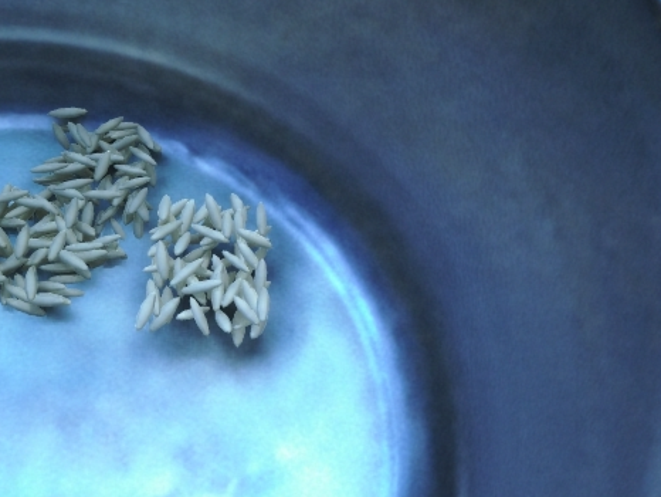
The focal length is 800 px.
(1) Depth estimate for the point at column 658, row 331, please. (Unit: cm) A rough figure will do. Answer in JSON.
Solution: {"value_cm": 7}
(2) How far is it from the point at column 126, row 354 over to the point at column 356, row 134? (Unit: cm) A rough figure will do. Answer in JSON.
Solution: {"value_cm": 6}
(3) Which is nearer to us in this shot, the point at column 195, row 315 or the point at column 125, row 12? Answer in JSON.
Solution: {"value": "point at column 195, row 315"}
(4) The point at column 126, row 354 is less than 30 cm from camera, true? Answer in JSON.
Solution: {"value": true}
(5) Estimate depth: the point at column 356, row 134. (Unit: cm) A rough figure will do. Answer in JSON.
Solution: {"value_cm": 15}
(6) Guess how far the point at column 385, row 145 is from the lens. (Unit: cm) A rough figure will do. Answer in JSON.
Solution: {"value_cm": 15}
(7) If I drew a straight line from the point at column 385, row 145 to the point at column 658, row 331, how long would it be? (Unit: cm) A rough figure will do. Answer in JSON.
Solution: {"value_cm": 8}
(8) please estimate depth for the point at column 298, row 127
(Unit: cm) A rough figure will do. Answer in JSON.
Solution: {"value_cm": 16}
